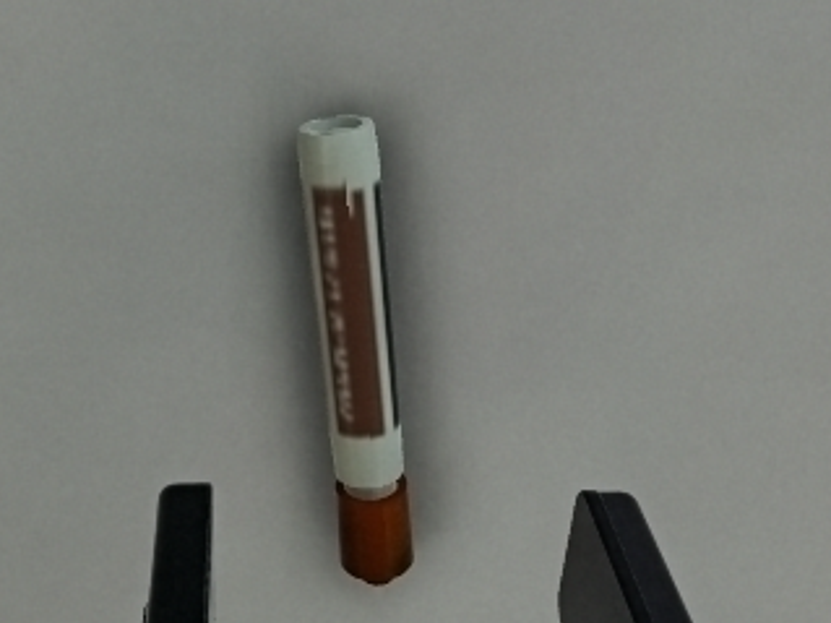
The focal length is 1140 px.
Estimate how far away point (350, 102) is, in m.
0.260
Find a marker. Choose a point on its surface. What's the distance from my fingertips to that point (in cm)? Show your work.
Where the fingertips would meet: at (389, 535), depth ≈ 15.3 cm
Marker: at (376, 467), depth ≈ 27.8 cm
Ahead = object depth − fingertip depth = 27.8 − 15.3 = 12.5 cm
Right of the fingertips ≈ 1.1 cm
Down from the fingertips ≈ 0.3 cm
Straight-line distance = √(ahead² + right² + down²) = √(12.5² + 1.1² + 0.3²) = 12.6 cm
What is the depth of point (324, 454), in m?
0.298
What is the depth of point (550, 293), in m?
0.278
